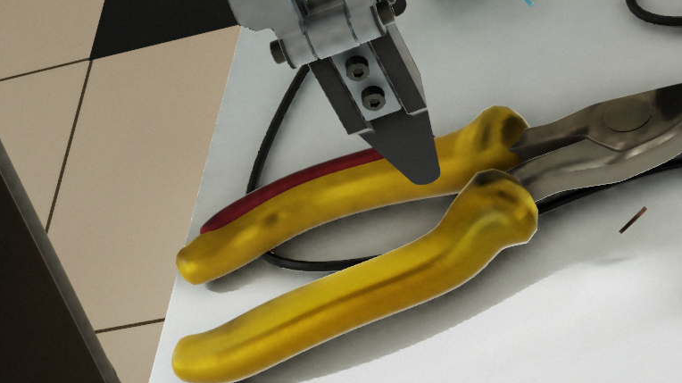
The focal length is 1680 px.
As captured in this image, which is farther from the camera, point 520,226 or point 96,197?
point 96,197

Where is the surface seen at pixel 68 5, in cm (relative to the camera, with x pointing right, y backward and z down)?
(-36.9, -226.9, -25.1)

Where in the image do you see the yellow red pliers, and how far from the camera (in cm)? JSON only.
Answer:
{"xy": [501, 205], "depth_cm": 46.9}

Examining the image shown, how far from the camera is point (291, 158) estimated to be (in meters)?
0.550

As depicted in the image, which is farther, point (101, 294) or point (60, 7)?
point (60, 7)

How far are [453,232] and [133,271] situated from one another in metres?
1.420

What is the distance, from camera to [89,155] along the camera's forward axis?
203.4 cm

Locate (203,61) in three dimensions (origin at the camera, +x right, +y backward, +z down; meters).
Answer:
(-0.170, -2.075, -0.161)

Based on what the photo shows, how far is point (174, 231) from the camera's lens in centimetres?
188.5

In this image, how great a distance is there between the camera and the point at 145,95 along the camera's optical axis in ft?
6.799

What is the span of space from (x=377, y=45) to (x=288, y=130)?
0.588ft

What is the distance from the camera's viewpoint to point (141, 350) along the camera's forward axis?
177.9 cm

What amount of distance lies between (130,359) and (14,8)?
725 millimetres

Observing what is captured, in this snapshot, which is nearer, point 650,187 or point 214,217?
point 650,187

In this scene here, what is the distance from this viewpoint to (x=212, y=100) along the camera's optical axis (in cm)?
201.6

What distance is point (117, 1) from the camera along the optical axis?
7.322 ft

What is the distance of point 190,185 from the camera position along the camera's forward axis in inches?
75.91

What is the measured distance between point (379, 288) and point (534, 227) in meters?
0.047
